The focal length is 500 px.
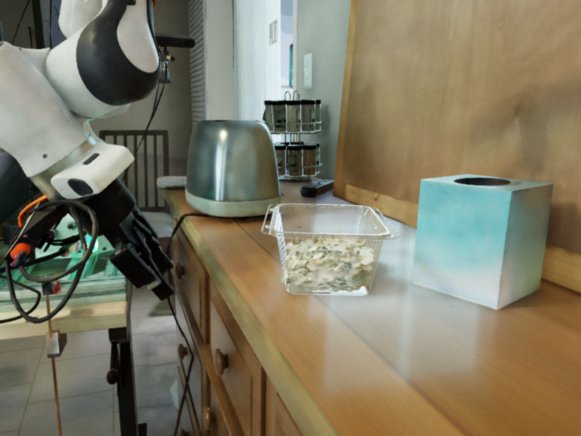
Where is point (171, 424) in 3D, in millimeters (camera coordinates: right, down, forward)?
(-423, 732, 1764)

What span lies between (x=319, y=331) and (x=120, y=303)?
1.733 feet

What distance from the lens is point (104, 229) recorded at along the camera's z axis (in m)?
0.616

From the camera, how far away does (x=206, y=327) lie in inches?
39.62

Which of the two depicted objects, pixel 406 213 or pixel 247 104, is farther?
pixel 247 104

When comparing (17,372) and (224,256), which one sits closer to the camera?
(224,256)

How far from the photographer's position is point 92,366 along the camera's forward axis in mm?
2147

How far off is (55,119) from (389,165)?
0.635m

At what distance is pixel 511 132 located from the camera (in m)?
0.690

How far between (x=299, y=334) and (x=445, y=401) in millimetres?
149

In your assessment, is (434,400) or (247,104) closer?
(434,400)

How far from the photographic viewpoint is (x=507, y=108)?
2.293ft

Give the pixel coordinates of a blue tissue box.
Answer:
(483, 250)

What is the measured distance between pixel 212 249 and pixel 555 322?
0.459m

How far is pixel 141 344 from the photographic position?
235.4 centimetres

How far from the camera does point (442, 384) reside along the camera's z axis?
1.260 feet

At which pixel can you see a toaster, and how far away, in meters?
[223, 186], 0.921 meters

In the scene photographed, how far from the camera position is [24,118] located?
0.538 metres

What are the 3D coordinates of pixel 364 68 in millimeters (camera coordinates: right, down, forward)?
(163, -331, 1102)

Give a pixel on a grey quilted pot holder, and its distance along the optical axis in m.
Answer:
[174, 182], 1.367 m
